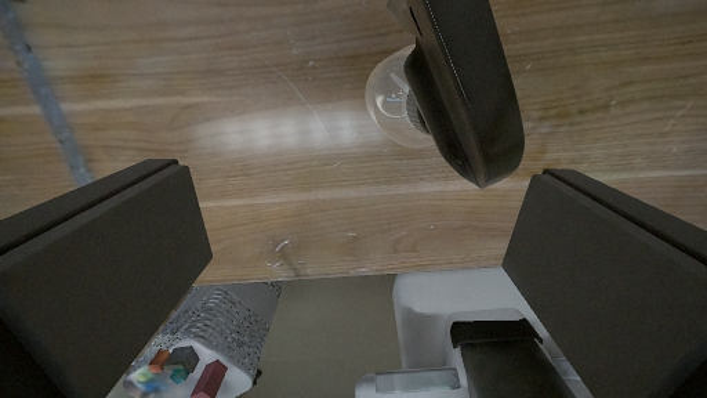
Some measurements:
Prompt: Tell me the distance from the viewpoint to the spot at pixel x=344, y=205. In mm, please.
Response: 293 mm

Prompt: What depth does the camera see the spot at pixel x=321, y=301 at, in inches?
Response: 58.3 in

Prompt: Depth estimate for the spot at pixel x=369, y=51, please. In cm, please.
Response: 23.4 cm

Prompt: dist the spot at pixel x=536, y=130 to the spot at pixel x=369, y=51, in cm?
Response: 18.0 cm

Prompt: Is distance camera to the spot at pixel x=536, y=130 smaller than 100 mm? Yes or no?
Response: no

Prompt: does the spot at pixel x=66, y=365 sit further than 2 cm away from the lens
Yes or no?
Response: yes

